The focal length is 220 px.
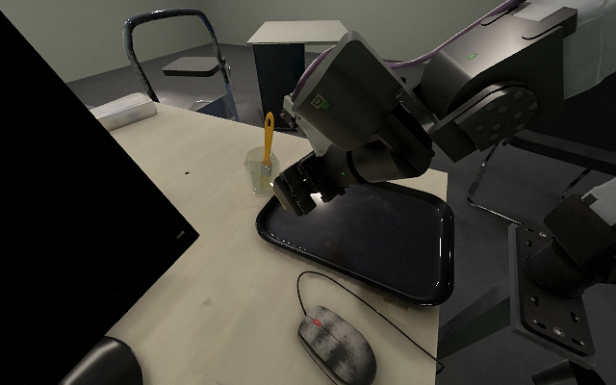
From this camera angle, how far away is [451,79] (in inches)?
6.04

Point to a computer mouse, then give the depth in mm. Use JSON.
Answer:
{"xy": [316, 336], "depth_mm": 281}

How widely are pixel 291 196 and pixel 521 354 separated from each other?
48.33 inches

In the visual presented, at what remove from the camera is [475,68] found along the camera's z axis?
13.9 cm

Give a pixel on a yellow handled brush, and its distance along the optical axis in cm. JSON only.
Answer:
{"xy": [269, 132], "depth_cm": 44.0}

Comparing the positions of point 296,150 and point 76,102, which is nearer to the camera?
point 76,102

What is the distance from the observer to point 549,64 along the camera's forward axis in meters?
0.13

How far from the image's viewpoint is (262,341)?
304mm

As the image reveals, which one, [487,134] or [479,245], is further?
[479,245]

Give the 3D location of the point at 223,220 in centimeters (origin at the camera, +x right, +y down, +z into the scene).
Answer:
(-17.3, 5.8, 45.7)

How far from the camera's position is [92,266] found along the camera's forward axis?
22.6 centimetres

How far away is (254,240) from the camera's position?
422mm

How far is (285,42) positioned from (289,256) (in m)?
1.87

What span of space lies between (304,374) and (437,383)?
87.2cm

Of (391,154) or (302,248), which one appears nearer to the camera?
(391,154)

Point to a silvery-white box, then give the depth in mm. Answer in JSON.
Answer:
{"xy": [131, 103], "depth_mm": 769}

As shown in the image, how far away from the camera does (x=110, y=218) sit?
239 millimetres

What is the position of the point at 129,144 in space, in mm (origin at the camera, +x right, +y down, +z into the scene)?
(-541, -144, 675)

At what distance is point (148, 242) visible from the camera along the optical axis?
269mm

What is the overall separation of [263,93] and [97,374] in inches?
80.46
